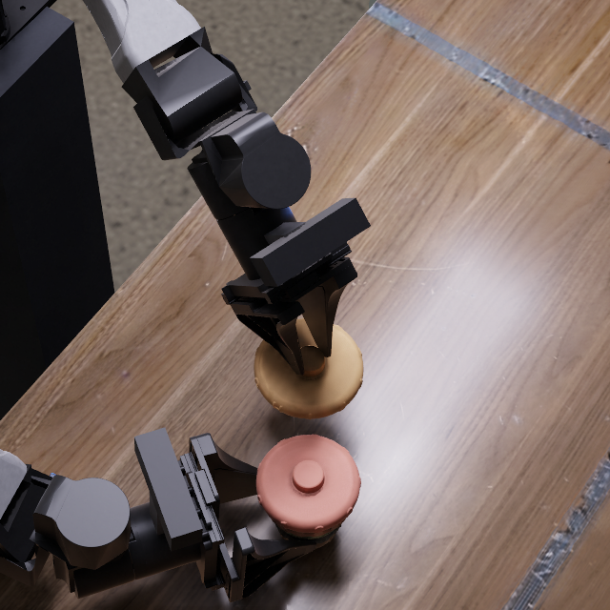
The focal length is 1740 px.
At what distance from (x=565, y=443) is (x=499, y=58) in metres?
0.435

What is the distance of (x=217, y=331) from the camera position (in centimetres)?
159.6

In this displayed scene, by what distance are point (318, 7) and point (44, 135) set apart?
1152 millimetres

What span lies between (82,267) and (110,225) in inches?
22.82

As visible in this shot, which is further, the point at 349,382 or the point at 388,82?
the point at 388,82

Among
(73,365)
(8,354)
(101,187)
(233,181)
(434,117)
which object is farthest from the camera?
(101,187)

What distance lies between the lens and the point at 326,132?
1.713 m

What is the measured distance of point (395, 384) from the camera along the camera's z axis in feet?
5.154

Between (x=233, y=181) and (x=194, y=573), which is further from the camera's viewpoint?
(x=194, y=573)

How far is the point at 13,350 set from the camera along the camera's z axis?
2200 mm

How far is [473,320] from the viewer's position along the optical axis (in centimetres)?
160.6

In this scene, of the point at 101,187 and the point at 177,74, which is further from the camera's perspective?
the point at 101,187

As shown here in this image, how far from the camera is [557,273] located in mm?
1634

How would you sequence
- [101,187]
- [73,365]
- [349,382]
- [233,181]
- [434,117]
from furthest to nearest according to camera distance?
[101,187] > [434,117] > [73,365] > [349,382] > [233,181]

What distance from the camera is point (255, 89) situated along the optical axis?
111.38 inches

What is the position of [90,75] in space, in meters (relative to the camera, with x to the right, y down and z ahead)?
(-0.351, -0.374, 2.837)

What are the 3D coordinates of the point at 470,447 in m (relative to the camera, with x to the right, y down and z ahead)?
(0.147, 0.126, 1.540)

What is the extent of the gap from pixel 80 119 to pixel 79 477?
52.8 centimetres

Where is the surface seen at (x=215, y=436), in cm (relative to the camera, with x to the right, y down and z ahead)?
(-7.9, 11.6, 154.1)

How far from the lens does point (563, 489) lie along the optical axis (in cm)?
152.1

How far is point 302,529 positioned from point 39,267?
0.713 m

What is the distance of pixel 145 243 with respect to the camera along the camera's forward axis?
2.673 m

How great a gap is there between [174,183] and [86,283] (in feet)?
1.992
